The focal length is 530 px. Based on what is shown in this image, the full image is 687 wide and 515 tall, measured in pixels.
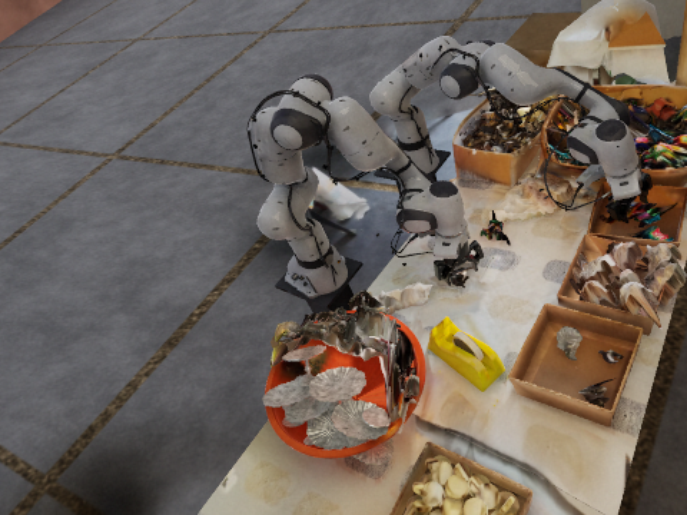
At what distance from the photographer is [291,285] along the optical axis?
1.764 metres

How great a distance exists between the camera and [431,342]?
138.8 cm

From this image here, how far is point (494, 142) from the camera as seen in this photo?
1.821 m

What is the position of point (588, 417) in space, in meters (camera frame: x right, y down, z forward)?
(0.553, 0.360, 1.158)

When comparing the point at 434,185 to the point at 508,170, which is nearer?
the point at 434,185

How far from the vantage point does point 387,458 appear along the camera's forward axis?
117.4 centimetres

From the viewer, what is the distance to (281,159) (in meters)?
1.326

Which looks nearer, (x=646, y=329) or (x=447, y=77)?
(x=646, y=329)

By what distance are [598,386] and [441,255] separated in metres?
0.487

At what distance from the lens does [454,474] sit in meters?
1.145

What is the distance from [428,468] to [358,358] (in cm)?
40.2

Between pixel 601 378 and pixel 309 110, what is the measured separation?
0.925 metres

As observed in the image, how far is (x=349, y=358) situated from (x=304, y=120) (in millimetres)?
674

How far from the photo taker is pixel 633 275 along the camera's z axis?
1.270 meters

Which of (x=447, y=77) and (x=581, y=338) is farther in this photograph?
(x=447, y=77)

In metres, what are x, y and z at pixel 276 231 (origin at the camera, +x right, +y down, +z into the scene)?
(-0.178, -0.071, 1.427)

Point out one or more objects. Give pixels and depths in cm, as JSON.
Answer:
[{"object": "yellow tape dispenser", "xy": [470, 361], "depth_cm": 126.3}, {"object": "open cardboard box", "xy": [538, 376], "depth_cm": 127.3}]

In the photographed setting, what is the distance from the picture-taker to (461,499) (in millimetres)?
1121
